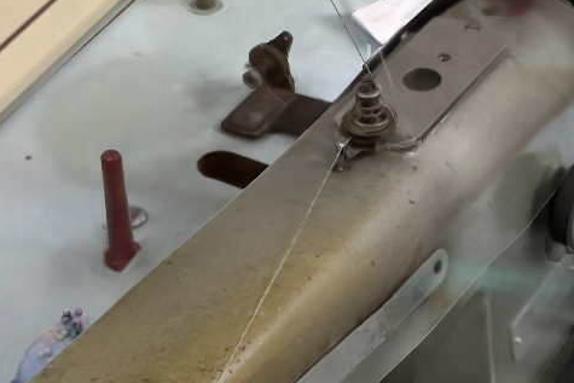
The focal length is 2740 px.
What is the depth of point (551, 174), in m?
1.281
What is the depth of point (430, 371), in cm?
130.8
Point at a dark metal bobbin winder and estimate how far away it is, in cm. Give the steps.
Position in the image: (276, 117)
Edge pixels: (217, 132), (294, 79)
Size in pixels = sqrt((294 - 217)^2 + (132 - 79)^2) = 93 px
Physical size ≈ 5.5 cm
Distance from the camera = focal length * physical size / size in pixels = 2740 * 5.5 / 93 = 162.0 cm
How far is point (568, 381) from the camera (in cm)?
133.7
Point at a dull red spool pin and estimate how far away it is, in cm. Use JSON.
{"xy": [119, 222], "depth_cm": 148.3}
